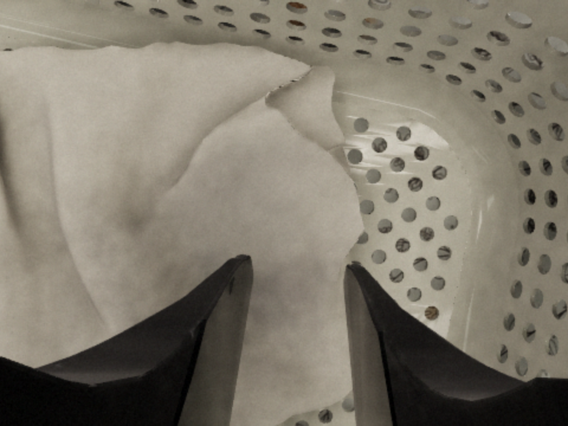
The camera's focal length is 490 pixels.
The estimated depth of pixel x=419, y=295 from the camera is 20.6 cm.
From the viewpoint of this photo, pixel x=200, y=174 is 18.3 cm away.
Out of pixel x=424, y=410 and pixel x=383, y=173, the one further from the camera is pixel x=383, y=173.
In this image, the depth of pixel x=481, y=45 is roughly 15.1 cm.
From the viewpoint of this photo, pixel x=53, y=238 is 19.6 cm away.
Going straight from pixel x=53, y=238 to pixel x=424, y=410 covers 17.2 cm.
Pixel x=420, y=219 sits 20.1 cm from the camera.
